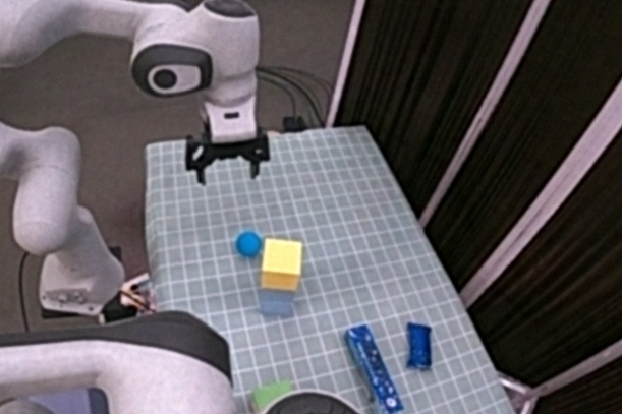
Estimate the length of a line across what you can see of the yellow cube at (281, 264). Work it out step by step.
Physical size ≈ 9.5 cm
Edge pixels: (279, 288), (284, 241)
Size in the image = √((284 - 279)² + (288 - 241)²) = 47 px
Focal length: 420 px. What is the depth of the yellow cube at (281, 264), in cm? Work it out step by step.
Distance = focal length × physical size / size in the image = 420 × 9.5 / 47 = 84.9 cm
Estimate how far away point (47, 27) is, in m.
0.40
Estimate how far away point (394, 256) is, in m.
1.10
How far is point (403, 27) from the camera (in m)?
1.11
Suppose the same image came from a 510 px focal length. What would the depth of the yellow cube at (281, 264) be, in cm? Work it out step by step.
Distance = focal length × physical size / size in the image = 510 × 9.5 / 47 = 103.1 cm
